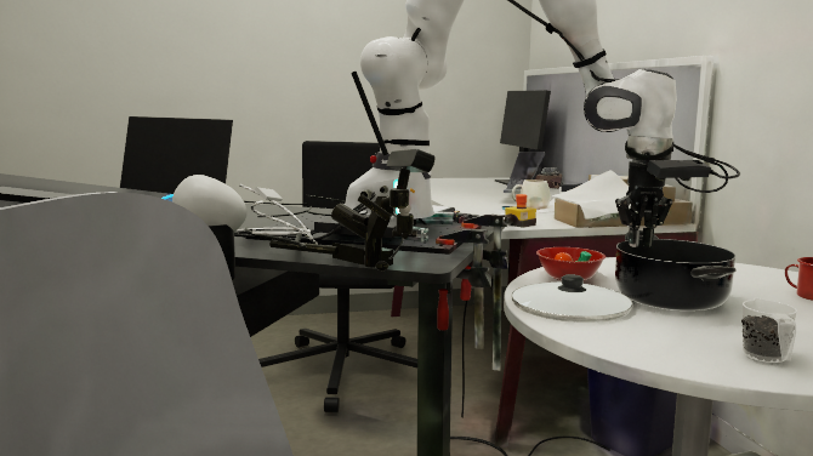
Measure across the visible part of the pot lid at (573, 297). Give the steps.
Real span ~ 24.4 cm
Opposite edges: (512, 292), (633, 303)
Apparent span = sqrt((633 - 512)**2 + (303 - 292)**2) = 121 px
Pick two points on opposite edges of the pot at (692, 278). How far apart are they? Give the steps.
Real span ~ 23.7 cm
Opposite edges: (615, 262), (732, 286)
Apparent span = sqrt((732 - 615)**2 + (286 - 262)**2) = 119 px
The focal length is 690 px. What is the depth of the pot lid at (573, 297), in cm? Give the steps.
Distance = focal length * real span / apparent span = 690 * 24.4 / 121 = 139.1 cm
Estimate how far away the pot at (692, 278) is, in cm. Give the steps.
Distance = focal length * real span / apparent span = 690 * 23.7 / 119 = 137.4 cm
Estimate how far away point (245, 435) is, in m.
0.600
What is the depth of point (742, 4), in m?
2.283
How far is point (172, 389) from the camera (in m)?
0.558
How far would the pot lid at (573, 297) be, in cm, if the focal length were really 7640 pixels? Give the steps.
Distance = focal length * real span / apparent span = 7640 * 24.4 / 121 = 1540.6 cm
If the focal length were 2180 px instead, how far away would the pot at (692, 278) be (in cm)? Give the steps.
Distance = focal length * real span / apparent span = 2180 * 23.7 / 119 = 434.2 cm
